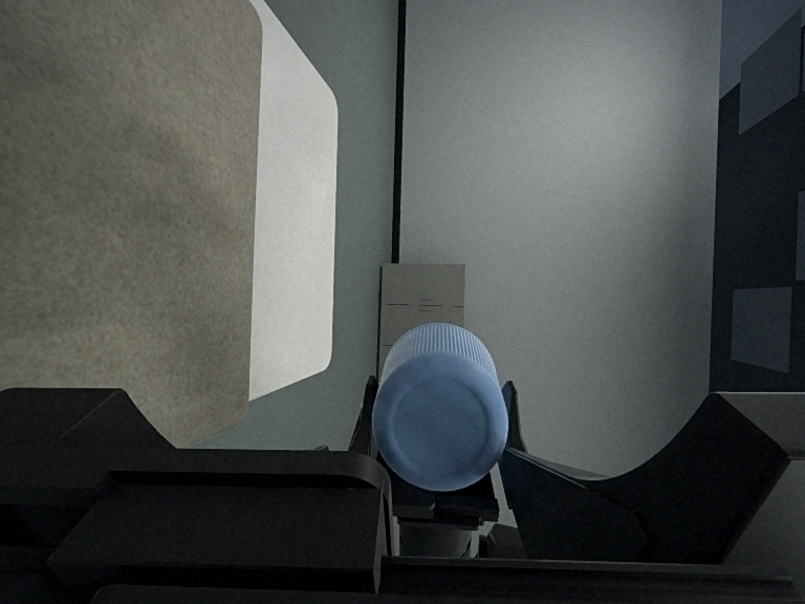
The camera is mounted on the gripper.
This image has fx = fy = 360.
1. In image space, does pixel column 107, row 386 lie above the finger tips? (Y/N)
Y
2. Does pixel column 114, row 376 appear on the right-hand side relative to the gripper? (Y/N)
N
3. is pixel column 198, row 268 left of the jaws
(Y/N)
Y
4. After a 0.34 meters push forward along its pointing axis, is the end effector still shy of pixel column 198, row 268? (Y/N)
N
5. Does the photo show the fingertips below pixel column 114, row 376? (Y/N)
Y
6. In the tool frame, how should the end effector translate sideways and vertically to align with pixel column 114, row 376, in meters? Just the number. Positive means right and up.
(-0.239, -0.054)
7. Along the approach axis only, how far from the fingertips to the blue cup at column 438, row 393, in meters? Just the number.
0.008
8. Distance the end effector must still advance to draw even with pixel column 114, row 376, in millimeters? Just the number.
111
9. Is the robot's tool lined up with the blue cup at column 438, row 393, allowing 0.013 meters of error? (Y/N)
N
